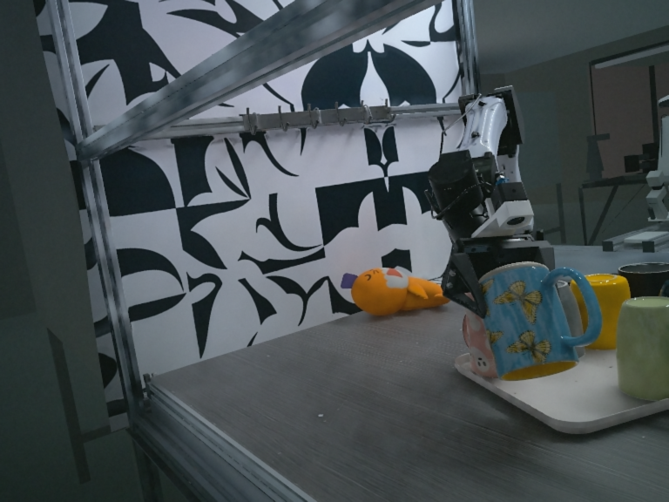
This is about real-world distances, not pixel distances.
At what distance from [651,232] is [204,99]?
4.915 ft

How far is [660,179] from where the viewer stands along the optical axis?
151.4cm

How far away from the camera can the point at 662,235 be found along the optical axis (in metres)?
1.496

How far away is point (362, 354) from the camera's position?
0.950 meters

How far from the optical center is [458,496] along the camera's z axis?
50.5 centimetres

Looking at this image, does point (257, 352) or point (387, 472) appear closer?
point (387, 472)

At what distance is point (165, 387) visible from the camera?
36.39 inches

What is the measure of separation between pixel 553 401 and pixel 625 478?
6.49 inches

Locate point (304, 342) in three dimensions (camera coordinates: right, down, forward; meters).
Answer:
(-0.058, 0.177, 1.067)

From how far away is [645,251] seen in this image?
145.3 cm

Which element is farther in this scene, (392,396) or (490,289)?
(392,396)

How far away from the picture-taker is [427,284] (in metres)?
1.188

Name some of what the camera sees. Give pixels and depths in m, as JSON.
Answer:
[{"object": "blue mug", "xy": [531, 343], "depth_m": 0.578}, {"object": "orange plush toy", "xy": [395, 295], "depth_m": 1.151}]

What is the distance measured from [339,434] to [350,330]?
1.473 ft

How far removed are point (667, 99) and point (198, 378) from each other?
0.778m

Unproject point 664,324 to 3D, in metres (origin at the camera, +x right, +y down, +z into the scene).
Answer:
(0.363, 0.081, 0.610)

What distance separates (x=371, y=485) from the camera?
1.790ft

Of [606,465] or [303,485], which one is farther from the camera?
[303,485]
